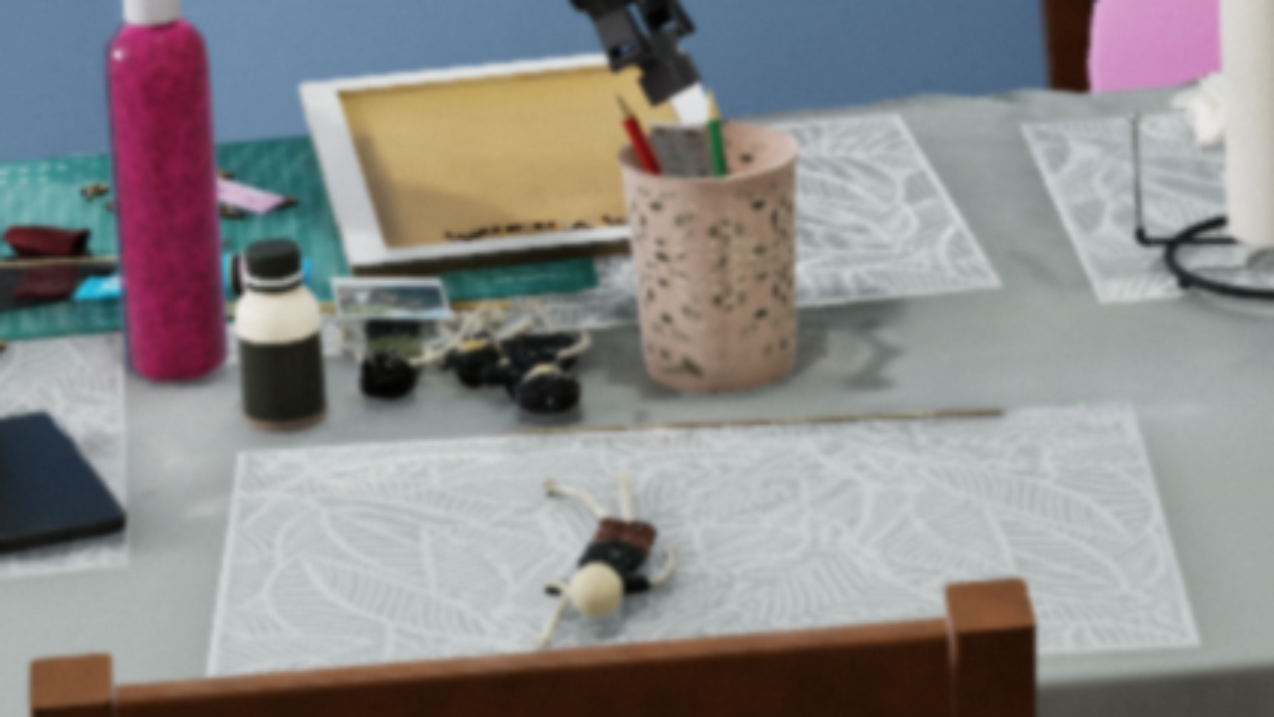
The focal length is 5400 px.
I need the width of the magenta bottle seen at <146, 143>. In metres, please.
0.05

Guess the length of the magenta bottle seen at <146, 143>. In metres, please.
0.20

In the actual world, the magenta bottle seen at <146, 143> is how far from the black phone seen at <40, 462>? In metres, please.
0.18

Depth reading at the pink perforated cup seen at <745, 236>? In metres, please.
2.75

